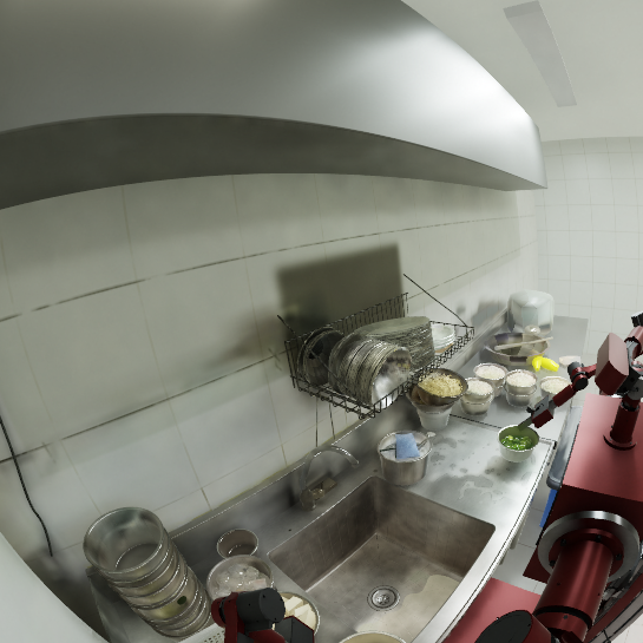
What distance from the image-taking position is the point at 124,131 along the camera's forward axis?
1.142ft

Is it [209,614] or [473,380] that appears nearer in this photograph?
[209,614]

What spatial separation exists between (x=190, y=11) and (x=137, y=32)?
0.098 m

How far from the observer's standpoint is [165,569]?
47.5cm

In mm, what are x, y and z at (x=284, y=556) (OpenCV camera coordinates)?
(-114, 769, 912)

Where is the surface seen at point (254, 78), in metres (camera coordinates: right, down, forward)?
(-0.101, -0.373, 0.415)

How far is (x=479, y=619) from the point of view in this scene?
2.696 feet

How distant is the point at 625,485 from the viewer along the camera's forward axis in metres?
0.313

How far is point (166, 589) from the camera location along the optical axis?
18.52 inches

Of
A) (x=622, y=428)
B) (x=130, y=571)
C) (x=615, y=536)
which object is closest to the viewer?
(x=615, y=536)

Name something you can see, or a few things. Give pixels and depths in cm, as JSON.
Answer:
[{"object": "white plastic basket", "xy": [191, 641], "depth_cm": 47.8}]

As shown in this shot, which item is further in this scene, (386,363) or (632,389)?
(386,363)

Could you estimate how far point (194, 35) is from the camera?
335 millimetres

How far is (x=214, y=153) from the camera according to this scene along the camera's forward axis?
579mm

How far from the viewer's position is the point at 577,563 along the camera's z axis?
0.279 m

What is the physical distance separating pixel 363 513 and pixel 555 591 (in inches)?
39.86

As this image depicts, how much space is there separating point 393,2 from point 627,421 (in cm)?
113.9

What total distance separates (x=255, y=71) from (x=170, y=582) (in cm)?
92.5
